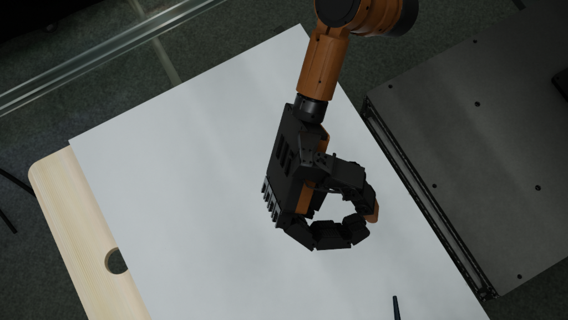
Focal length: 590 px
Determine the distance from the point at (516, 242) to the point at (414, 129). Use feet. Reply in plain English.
The direct distance between the point at (516, 242) and the point at (414, 129) works out to 1.1ft.

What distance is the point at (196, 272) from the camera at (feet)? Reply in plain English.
The camera sees the point at (196, 272) at a depth of 3.4ft.

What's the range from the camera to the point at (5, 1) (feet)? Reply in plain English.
The depth of the point at (5, 1) is 5.7ft.

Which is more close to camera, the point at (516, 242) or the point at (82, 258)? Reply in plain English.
Of the point at (516, 242) and the point at (82, 258), the one in front from the camera's view is the point at (82, 258).

